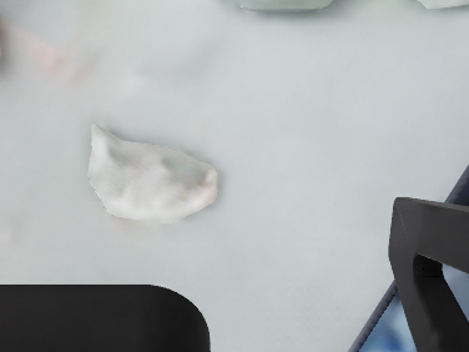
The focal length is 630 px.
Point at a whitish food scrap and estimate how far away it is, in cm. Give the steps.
Position in the image: (150, 185)
Edges: (90, 165), (211, 202)
Apparent size = √((211 − 90)² + (202 − 165)²) = 127 px
Actual size ≈ 5.3 cm
Depth = focal length × actual size ÷ apparent size = 630 × 5.3 ÷ 127 = 26.3 cm
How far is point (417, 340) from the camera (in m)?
0.121
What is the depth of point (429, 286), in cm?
12.0
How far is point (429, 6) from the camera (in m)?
0.274
